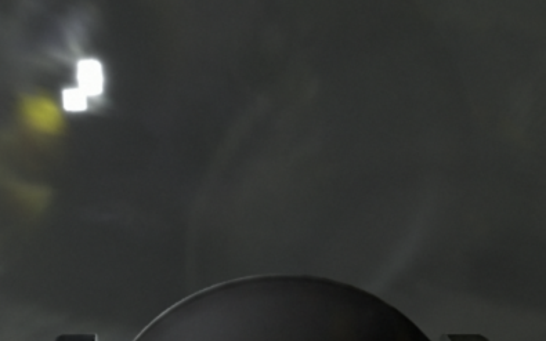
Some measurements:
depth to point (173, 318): 8 centimetres.
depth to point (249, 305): 8 centimetres.
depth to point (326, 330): 8 centimetres.
